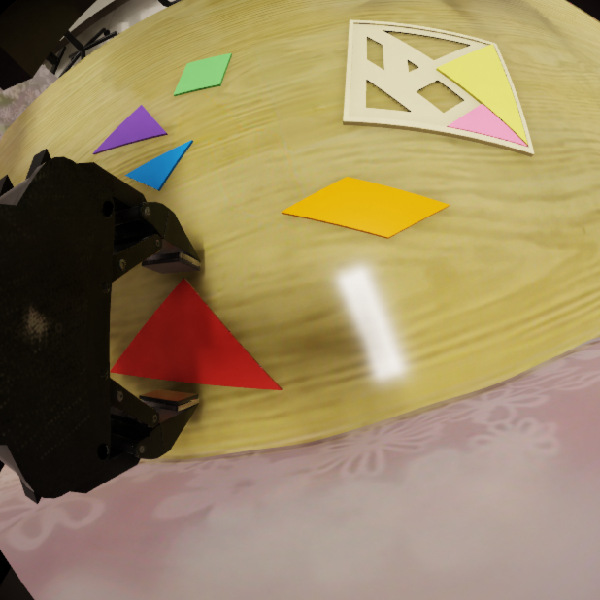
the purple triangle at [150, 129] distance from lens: 0.189 metres.
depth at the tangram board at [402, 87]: 0.160 metres.
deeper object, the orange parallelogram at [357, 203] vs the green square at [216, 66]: The green square.
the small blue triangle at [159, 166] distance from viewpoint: 0.181 metres.
